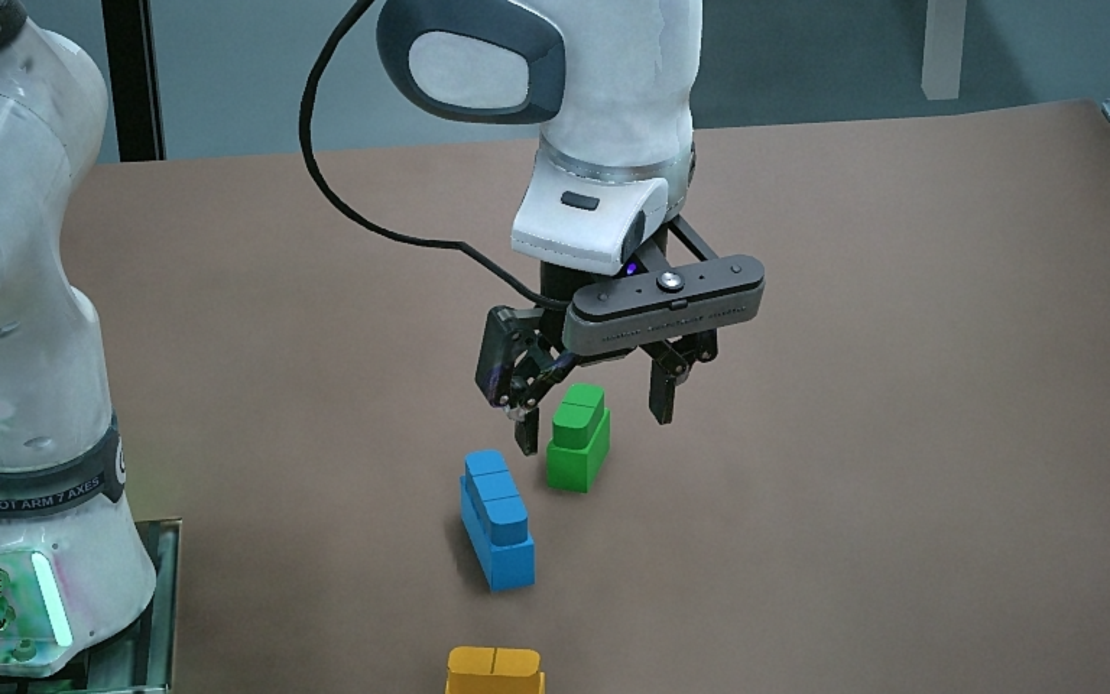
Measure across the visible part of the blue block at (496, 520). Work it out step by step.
True size ≈ 10.7 cm
Opposite edges: (470, 454), (523, 586)
Size in the image = √((523 − 470)² + (586 − 454)²) = 142 px
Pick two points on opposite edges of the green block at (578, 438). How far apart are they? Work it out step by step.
True size ≈ 8.2 cm
Opposite edges: (570, 491), (588, 384)
Size in the image = √((588 − 570)² + (491 − 384)²) = 109 px
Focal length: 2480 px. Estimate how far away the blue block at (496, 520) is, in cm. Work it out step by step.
Distance = focal length × true size / size in the image = 2480 × 10.7 / 142 = 186.9 cm
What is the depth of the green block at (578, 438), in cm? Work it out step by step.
Distance = focal length × true size / size in the image = 2480 × 8.2 / 109 = 186.6 cm
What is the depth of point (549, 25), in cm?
135.1
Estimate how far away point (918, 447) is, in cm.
189.8
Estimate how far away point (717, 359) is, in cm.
200.7
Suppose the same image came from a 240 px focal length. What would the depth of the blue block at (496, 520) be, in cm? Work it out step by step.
Distance = focal length × true size / size in the image = 240 × 10.7 / 142 = 18.1 cm
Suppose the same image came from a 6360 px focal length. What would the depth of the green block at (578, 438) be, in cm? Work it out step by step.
Distance = focal length × true size / size in the image = 6360 × 8.2 / 109 = 478.5 cm
